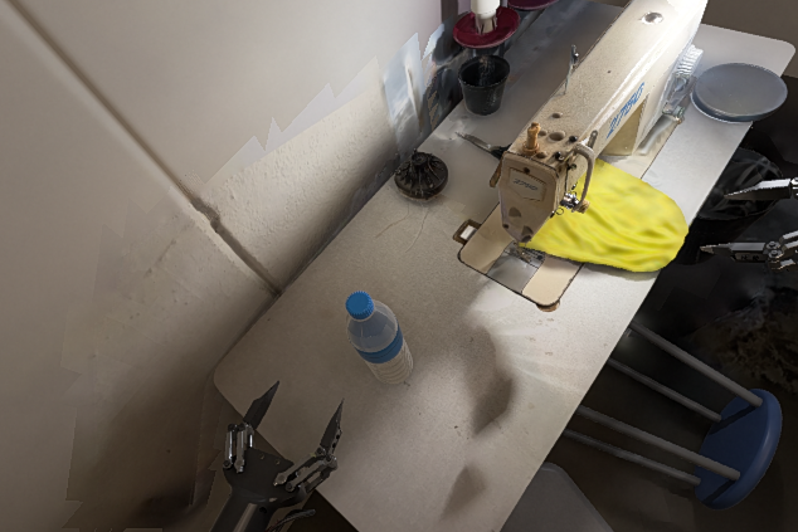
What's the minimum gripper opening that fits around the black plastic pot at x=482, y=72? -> 8.9 cm.
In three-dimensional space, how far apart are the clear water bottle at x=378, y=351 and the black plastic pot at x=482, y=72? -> 69.1 cm.
